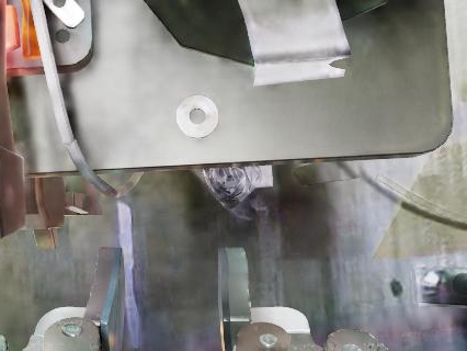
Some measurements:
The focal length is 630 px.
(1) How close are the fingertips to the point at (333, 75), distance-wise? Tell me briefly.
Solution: Something like 13.2 cm.
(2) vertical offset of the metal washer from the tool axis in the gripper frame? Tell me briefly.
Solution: Should be 1.8 cm up.
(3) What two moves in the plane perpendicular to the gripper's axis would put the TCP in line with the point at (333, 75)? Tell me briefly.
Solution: You'd move 6.7 cm right and 3.1 cm up.
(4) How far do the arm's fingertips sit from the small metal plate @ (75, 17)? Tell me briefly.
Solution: roughly 13.0 cm
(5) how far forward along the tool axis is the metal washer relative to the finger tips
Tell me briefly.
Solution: About 10.3 cm.
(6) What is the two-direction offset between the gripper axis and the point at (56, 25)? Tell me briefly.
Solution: It's 5.1 cm left and 5.1 cm up.
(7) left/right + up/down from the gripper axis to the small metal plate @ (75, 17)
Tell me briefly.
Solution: Go 4.3 cm left and 5.5 cm up.
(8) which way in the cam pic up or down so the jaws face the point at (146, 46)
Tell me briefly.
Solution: Looks like up.
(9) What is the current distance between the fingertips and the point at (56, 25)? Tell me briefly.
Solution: The point at (56, 25) is 13.3 cm away.
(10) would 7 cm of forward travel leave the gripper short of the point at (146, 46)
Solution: yes
